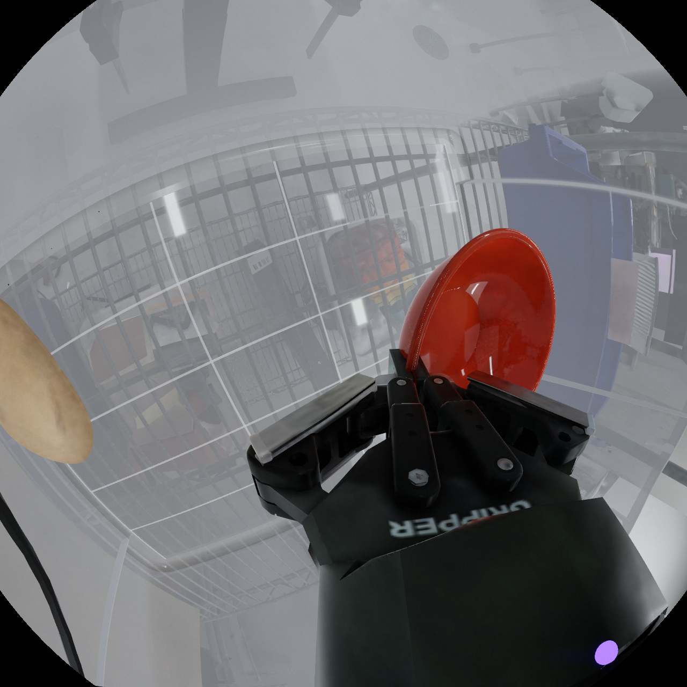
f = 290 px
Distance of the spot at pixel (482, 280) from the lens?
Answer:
About 20.3 cm.
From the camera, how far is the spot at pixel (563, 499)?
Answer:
That's 5.7 cm.
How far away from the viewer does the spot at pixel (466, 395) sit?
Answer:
Close to 11.8 cm.
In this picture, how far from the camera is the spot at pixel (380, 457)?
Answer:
8.4 cm.
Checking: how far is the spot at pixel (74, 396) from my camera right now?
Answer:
Depth: 13.0 cm.
